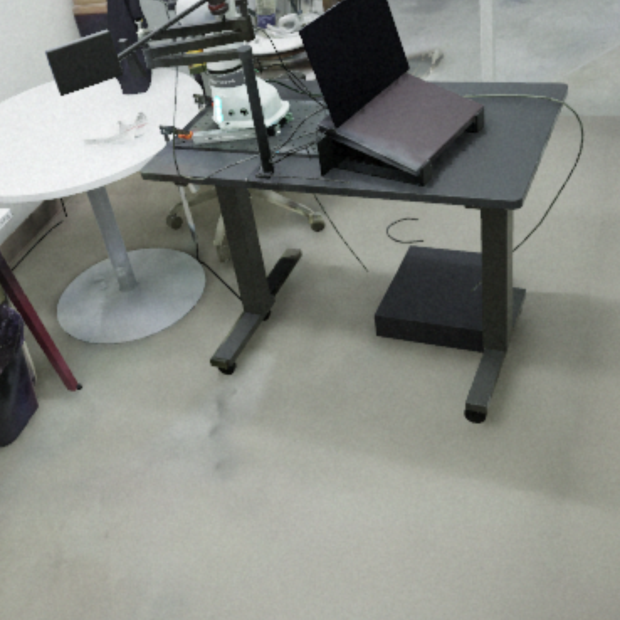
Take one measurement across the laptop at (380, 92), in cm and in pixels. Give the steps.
True span ~ 44.1 cm
Edges: (318, 16), (435, 159)
Span in pixels = sqrt((435 - 318)**2 + (159 - 16)**2) = 185 px
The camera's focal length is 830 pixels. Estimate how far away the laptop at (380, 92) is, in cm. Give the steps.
Depth = focal length * true span / span in pixels = 830 * 44.1 / 185 = 197.9 cm
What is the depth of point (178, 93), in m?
2.865
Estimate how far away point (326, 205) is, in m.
3.516
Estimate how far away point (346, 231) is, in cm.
334.0
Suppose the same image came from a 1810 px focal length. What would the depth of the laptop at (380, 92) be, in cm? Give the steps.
Depth = focal length * true span / span in pixels = 1810 * 44.1 / 185 = 431.5 cm
